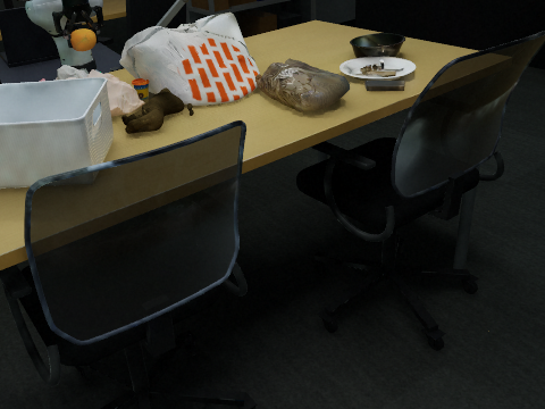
Prompt: Need depth of the point at x=64, y=155 from the camera.
Options: 4.0 feet | 2.4 feet
Response: 4.0 feet

Prompt: dist the point at x=201, y=395 to the white patterned bag at x=199, y=75?
Options: 1.8 feet | 5.1 feet | 3.1 feet
Response: 3.1 feet

Prompt: Which is closest to the camera between the point at x=1, y=74 and the white plastic bin at x=25, y=133?
Options: the white plastic bin at x=25, y=133 | the point at x=1, y=74
Response: the white plastic bin at x=25, y=133

Prompt: Work out how far the orange fruit at x=82, y=43 is from the camera's viewpoint.
Options: 5.5 feet | 11.6 feet
Response: 5.5 feet

